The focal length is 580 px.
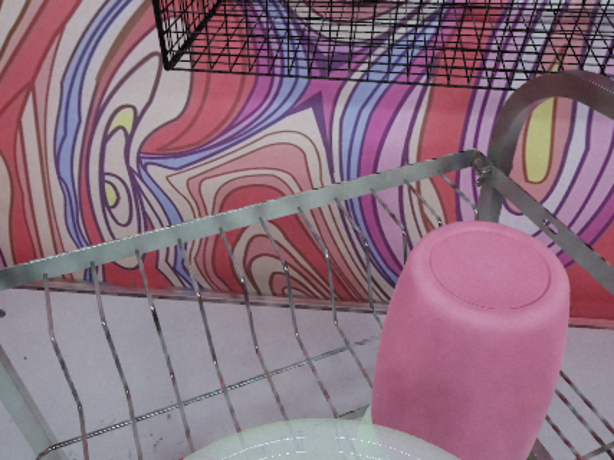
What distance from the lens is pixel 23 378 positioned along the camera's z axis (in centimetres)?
63.8

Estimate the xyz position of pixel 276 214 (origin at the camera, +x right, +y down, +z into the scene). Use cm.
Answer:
(-1.8, -0.9, 33.8)

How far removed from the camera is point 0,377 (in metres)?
0.305

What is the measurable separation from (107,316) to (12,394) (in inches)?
15.71

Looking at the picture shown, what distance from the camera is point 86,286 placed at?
30.17 inches

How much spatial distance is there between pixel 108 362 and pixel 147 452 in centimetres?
12.7

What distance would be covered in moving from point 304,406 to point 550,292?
0.442 m

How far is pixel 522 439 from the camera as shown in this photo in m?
0.234

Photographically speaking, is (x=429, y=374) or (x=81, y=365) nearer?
(x=429, y=374)

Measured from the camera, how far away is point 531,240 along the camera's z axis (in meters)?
0.227

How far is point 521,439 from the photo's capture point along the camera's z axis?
233 mm

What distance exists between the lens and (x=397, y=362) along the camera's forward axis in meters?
0.231

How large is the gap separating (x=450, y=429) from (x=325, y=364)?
429 mm

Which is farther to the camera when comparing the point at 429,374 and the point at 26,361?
the point at 26,361

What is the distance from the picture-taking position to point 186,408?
0.607 metres

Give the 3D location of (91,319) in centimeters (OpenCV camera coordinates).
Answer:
(-26.2, 10.9, 70.3)

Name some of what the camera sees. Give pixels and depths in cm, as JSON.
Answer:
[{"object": "silver dish rack", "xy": [587, 91], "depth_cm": 27.6}, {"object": "black wire basket", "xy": [171, 61], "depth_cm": 37.1}, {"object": "pink cup", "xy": [457, 367], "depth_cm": 20.9}]

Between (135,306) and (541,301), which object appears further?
(135,306)
